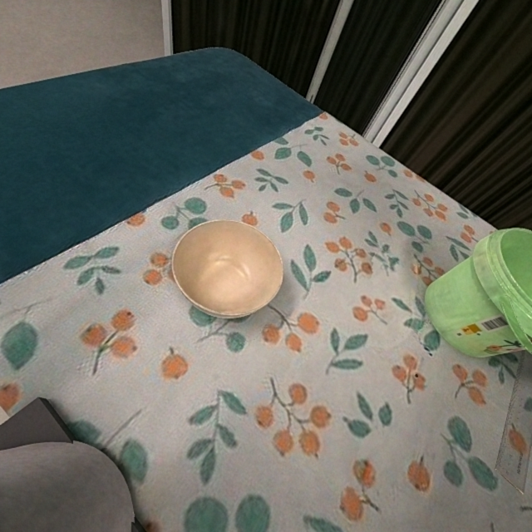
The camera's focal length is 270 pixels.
How far away from the viewer does the beige bowl @ (218, 276) sit? Roughly is fine.
=> 33 cm
For a 9.4 cm opening, is the beige bowl @ (218, 276) narrow enough? Answer yes or no.
=> no
